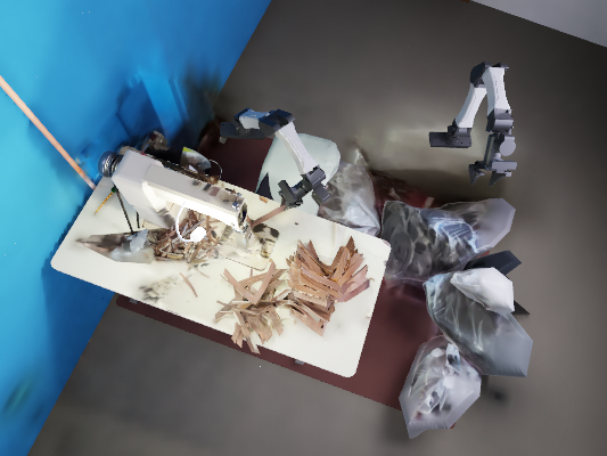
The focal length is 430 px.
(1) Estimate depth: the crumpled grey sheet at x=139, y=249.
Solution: around 5.5 feet
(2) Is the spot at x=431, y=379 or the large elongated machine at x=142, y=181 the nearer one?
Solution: the large elongated machine at x=142, y=181
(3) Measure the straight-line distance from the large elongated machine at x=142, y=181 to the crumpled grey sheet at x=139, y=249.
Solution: around 1.3 feet
